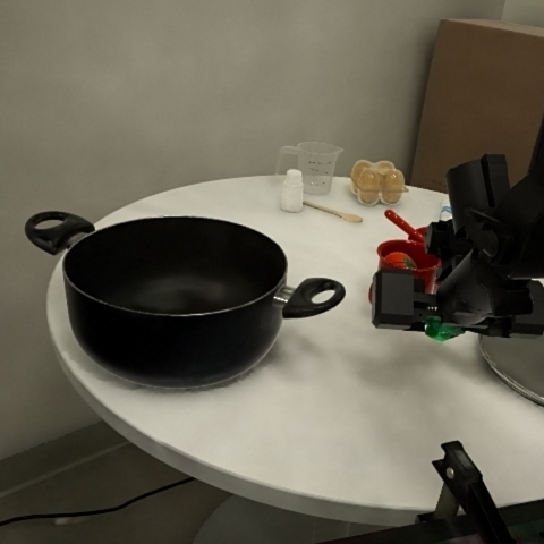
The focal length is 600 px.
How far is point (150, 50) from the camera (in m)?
1.164
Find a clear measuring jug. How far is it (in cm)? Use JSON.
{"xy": [320, 167], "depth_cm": 115.7}
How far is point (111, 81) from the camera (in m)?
1.141
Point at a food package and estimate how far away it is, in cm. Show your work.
Location: (376, 179)
Opposite edges: (350, 182), (404, 182)
Size in the image = 404 − 350 = 54 px
True size ≈ 11.1 cm
Distance from the camera = focal length × true size / size in the image = 600 × 11.1 / 54 = 123.3 cm
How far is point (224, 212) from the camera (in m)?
1.065
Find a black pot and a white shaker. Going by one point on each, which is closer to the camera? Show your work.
Black pot: pixel (163, 283), depth ≈ 79.5 cm
White shaker: pixel (292, 198), depth ≈ 108.9 cm
Comparison: 79.5 < 108.9
Closer: black pot
